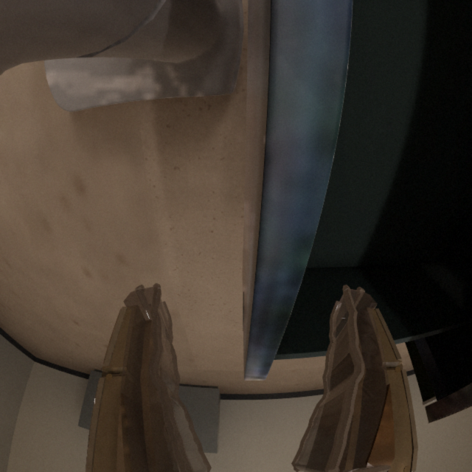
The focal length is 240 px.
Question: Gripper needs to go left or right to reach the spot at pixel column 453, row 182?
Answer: right

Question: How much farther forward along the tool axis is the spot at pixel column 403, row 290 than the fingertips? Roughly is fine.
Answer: roughly 6 cm

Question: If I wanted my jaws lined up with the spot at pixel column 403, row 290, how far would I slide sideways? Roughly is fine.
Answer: 18 cm to the right

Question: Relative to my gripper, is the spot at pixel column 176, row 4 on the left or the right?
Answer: left

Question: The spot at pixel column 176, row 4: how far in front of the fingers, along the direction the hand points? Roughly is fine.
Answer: roughly 16 cm

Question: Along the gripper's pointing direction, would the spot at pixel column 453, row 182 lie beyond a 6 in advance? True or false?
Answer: false

